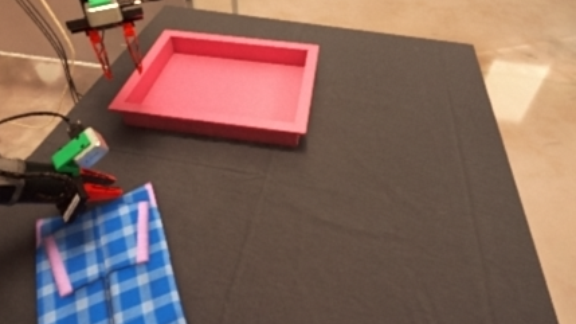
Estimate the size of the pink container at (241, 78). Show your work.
True size ≈ 37.8 cm
Edge pixels: (134, 73), (310, 96)
Size in the image = √((310 − 134)² + (96 − 73)²) = 177 px
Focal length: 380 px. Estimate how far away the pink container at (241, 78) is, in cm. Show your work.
Depth = focal length × true size ÷ size in the image = 380 × 37.8 ÷ 177 = 81.2 cm
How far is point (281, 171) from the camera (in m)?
0.699
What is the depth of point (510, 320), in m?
0.518
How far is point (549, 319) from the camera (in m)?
0.521
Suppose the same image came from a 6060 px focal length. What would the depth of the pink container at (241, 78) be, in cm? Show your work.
Depth = focal length × true size ÷ size in the image = 6060 × 37.8 ÷ 177 = 1294.2 cm
